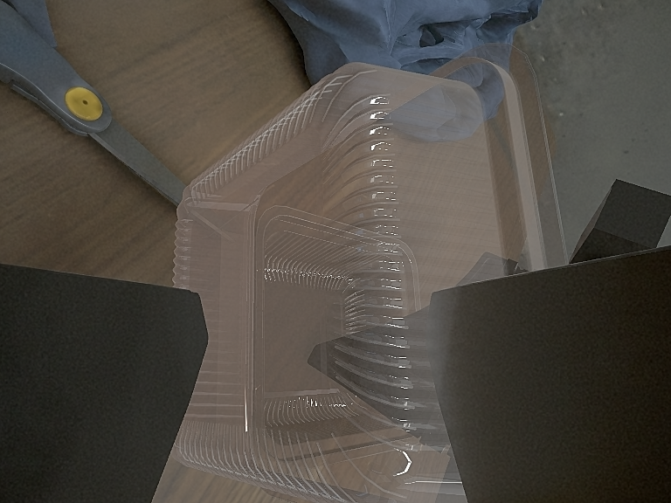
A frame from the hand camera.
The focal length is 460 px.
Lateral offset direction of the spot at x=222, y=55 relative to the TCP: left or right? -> Left.
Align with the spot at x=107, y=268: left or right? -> Left.
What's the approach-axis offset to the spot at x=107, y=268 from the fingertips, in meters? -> Around 0.107 meters.
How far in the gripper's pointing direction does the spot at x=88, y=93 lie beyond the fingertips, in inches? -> Around 5.9 inches.
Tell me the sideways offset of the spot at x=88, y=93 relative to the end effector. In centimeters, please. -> Left by 10.8 centimeters.
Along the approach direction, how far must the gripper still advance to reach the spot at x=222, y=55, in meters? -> Around 0.243 meters.
